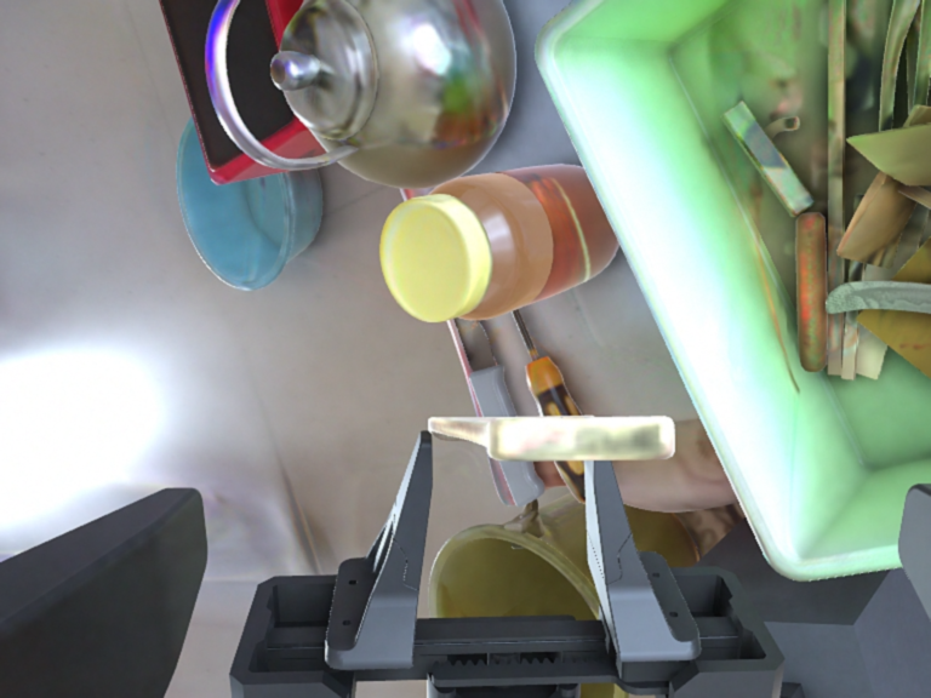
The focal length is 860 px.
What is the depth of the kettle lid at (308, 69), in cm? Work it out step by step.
True size ~ 6.6 cm
Edges: (270, 69), (377, 69)
Size in pixels = 377 - 270 = 107 px
Depth = focal length * true size / size in pixels = 860 * 6.6 / 107 = 53.0 cm
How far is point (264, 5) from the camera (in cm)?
101.5
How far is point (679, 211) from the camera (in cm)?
46.5
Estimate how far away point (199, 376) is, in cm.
188.6
